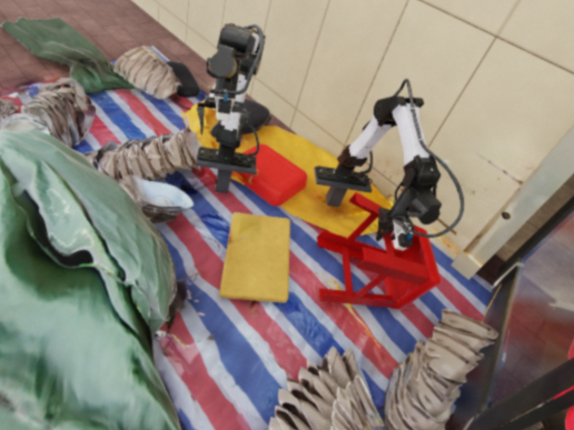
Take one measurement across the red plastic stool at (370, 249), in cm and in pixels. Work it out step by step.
Real size: about 38.9 cm
Edges: (317, 244), (434, 257)
Size in the image = sqrt((434 - 317)^2 + (257 - 244)^2) = 118 px
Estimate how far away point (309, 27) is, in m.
1.728
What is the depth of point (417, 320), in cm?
132.9
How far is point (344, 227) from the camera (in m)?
1.553
